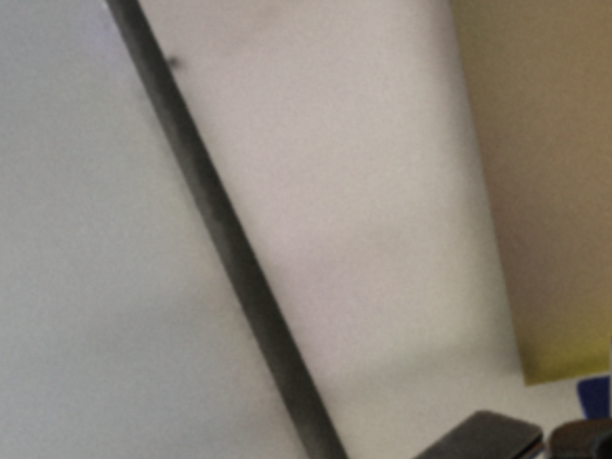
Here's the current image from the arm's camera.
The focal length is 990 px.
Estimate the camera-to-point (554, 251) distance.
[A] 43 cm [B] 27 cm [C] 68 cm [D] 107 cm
[B]
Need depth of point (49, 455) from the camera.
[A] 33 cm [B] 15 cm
[A]
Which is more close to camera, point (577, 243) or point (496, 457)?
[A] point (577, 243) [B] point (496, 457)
[B]
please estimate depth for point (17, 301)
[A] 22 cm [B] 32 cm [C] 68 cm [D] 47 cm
[B]
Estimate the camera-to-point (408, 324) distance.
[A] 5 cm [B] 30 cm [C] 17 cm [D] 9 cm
[B]
